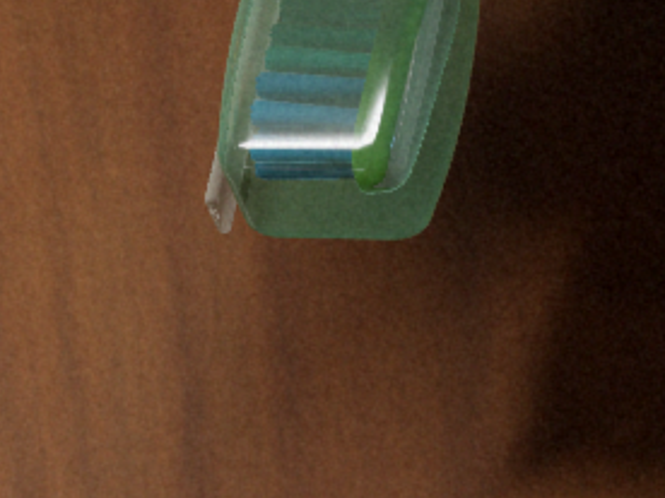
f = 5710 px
From where this photo was taken, how far away is pixel (x=249, y=357) (centimetres)? Answer in a sentence.
=> From the lens, pixel (x=249, y=357) is about 64 centimeters away.
Depth reading at pixel (x=350, y=311) (centimetres)? Answer in a sentence.
=> Pixel (x=350, y=311) lies at roughly 65 centimeters from the camera.
Is the gap between the camera and pixel (x=20, y=176) smaller than 90 centimeters?
=> yes
How far back from the lens is pixel (x=51, y=135) (centimetres)? Answer in a sentence.
=> Seen from the camera, pixel (x=51, y=135) lies at a depth of 66 centimeters.
what depth is pixel (x=145, y=441) at
[centimetres] Answer in a sentence.
=> The estimated depth of pixel (x=145, y=441) from the camera is 63 centimeters.
